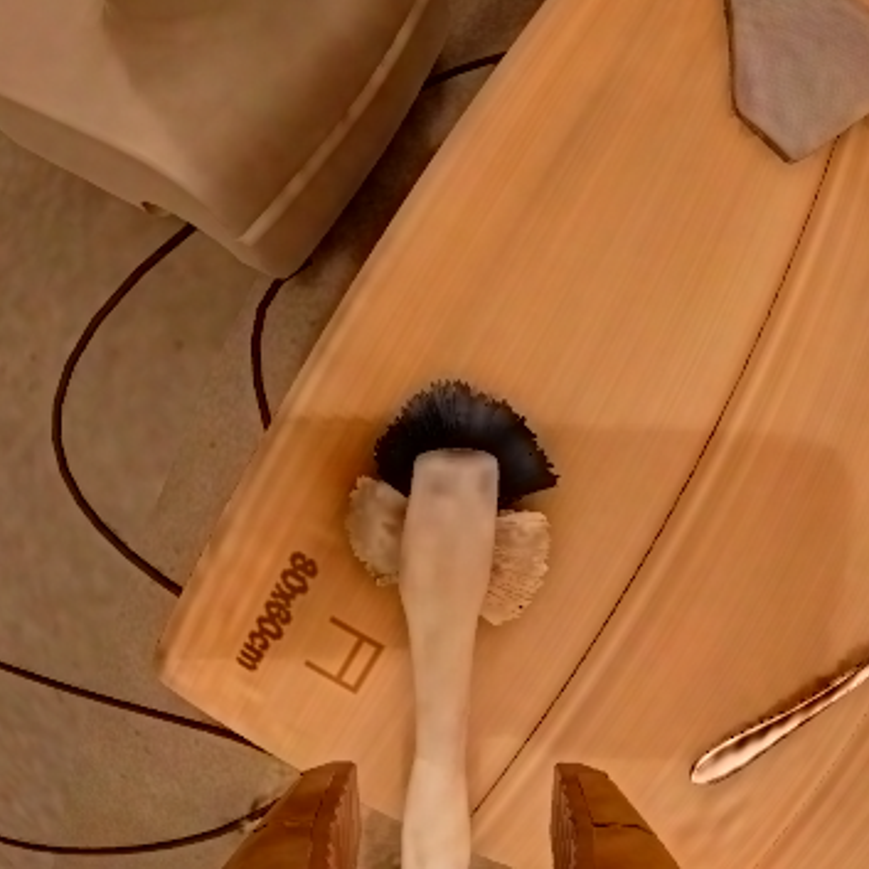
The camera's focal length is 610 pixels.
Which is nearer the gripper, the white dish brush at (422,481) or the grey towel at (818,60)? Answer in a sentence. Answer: If you compare the grey towel and the white dish brush, the one nearest the gripper jaws is the white dish brush.
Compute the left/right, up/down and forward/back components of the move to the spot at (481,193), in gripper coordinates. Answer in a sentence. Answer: Move the gripper 0.9 cm right, 19.1 cm up and 7.7 cm forward.
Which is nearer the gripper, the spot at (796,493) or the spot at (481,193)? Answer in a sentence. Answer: If you compare the spot at (481,193) and the spot at (796,493), the one nearest the gripper jaws is the spot at (796,493).
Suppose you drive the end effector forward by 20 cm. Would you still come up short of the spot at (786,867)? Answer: no
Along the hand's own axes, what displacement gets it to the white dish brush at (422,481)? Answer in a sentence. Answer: Move the gripper 1.0 cm left, 8.5 cm up and 3.8 cm forward.
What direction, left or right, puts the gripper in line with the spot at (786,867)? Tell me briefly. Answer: Measured against the claw, the spot at (786,867) lies right.
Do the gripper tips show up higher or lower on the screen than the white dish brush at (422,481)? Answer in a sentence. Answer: The gripper tips are lower in the image.
